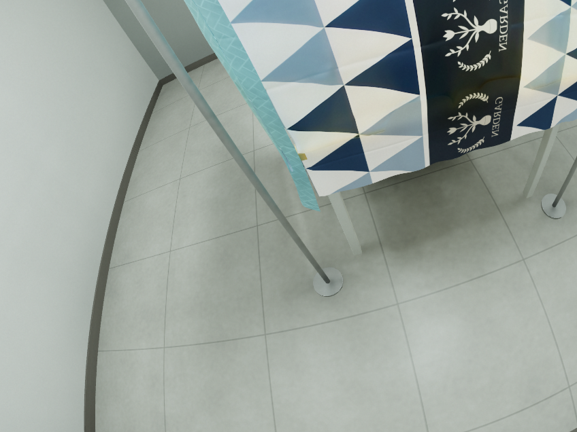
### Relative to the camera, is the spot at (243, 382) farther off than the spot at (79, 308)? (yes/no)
No.

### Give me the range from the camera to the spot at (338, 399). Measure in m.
1.10 m.

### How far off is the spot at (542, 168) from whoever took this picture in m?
1.03 m.

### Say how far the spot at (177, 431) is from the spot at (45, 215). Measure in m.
1.45 m.

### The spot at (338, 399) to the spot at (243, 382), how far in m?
0.43 m.

